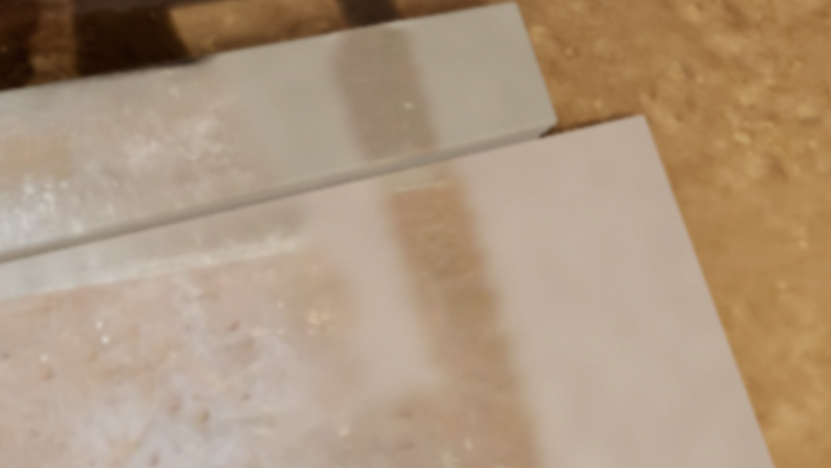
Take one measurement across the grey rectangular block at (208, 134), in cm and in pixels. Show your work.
Physical size: about 12.0 cm
Opposite edges: (193, 56), (224, 209)
Apparent size = sqrt((224 - 193)^2 + (209 - 56)^2) = 156 px
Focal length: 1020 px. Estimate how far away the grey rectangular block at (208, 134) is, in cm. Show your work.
Depth = focal length * physical size / apparent size = 1020 * 12.0 / 156 = 78.5 cm
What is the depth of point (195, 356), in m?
0.748
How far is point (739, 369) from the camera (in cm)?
88.8
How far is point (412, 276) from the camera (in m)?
0.813
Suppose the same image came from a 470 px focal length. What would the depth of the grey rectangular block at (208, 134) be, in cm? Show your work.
Depth = focal length * physical size / apparent size = 470 * 12.0 / 156 = 36.2 cm
